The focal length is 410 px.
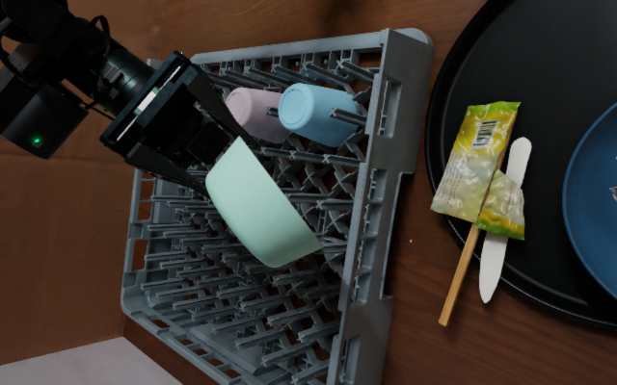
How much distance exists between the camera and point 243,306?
0.54 meters

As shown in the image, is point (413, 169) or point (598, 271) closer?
point (598, 271)

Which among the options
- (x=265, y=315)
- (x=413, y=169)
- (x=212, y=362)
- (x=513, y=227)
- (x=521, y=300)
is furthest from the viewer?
(x=212, y=362)

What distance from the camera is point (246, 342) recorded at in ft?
1.82

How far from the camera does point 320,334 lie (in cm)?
50.1

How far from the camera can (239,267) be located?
2.208 feet

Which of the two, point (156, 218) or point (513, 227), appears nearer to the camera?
point (513, 227)

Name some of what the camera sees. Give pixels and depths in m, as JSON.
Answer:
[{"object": "white plastic knife", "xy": [488, 282], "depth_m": 0.412}, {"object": "light brown wooden stick", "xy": [474, 234], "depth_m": 0.421}, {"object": "grey dishwasher rack", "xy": [186, 318], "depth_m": 0.747}, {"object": "light green bowl", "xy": [277, 236], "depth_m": 0.306}]

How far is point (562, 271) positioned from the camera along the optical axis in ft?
1.27

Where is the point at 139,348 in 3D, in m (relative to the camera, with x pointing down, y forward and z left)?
(0.346, 0.904, 0.373)

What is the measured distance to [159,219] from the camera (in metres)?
0.78

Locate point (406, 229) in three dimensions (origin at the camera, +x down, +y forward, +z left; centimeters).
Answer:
(4.5, 49.9, -11.9)

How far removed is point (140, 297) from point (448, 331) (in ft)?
1.88

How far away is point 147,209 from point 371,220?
0.61m

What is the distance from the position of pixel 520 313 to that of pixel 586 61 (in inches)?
9.89

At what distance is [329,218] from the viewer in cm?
56.3

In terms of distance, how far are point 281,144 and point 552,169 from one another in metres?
0.35

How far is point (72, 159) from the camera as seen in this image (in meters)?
0.80
